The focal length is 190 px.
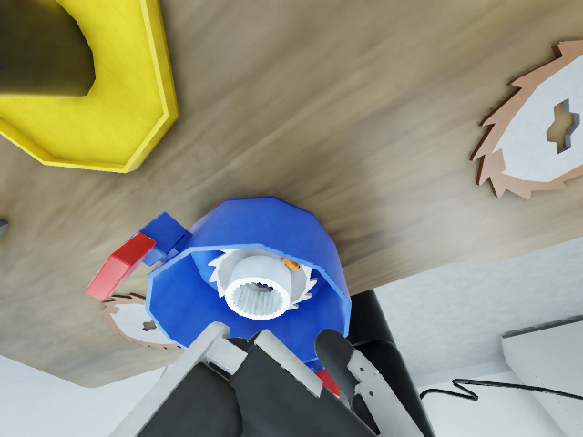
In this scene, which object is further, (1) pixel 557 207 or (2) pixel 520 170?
(1) pixel 557 207

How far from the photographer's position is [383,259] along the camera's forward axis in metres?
0.24

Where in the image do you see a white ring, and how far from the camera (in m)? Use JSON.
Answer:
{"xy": [242, 305], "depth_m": 0.210}

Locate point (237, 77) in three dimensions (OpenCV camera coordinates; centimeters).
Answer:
(-4.3, -11.1, 14.8)

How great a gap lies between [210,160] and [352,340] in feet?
1.50

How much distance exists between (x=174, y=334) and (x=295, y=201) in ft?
0.62

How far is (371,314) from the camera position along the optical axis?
44.8 cm

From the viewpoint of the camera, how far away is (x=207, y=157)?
18.0 cm

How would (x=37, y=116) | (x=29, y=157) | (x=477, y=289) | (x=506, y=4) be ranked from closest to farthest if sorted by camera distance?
1. (x=506, y=4)
2. (x=37, y=116)
3. (x=29, y=157)
4. (x=477, y=289)

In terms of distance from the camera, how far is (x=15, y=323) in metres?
0.34

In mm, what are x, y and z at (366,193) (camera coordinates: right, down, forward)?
(78, -26, 194)

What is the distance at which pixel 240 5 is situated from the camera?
128 millimetres

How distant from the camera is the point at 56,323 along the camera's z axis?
334 millimetres

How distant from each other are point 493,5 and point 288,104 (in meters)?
0.15

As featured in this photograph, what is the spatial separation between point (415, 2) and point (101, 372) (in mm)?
783

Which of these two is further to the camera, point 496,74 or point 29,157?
point 29,157

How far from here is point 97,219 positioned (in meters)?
0.22

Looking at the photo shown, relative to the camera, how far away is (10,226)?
0.749ft
